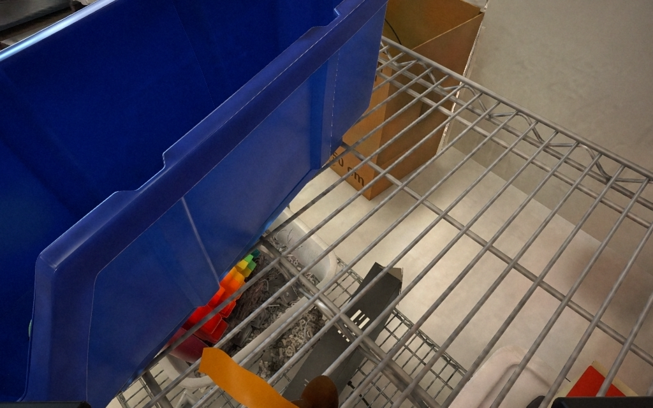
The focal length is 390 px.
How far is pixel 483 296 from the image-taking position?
0.850 feet

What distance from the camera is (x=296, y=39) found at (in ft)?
1.156

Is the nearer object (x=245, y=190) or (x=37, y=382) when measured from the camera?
(x=37, y=382)

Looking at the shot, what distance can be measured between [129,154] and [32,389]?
16.7 cm

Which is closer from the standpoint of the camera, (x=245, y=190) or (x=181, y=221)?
(x=181, y=221)

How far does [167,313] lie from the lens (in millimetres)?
221

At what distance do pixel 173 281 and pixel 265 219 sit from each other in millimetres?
89

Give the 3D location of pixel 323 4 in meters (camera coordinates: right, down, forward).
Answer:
(-0.002, -0.165, 0.321)

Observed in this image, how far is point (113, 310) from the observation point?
0.177 m

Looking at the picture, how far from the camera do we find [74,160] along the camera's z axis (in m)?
0.245

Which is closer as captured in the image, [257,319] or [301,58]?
[301,58]

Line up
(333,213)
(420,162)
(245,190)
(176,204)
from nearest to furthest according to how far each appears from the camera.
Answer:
(176,204), (245,190), (333,213), (420,162)

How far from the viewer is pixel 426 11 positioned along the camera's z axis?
1022mm

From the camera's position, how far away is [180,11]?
0.895 feet

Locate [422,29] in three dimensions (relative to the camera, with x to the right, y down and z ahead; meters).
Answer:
(0.263, -0.479, 1.059)

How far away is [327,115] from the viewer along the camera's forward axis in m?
0.273

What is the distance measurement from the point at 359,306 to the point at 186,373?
53.8 cm

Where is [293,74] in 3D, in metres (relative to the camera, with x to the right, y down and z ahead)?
(-0.016, -0.065, 0.193)

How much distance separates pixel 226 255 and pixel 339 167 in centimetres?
99.5

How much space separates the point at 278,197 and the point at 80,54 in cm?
14.7

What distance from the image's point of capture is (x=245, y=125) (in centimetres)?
17.7

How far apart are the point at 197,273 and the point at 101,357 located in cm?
5.8

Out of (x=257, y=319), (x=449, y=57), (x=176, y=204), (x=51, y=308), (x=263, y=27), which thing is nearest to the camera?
(x=51, y=308)
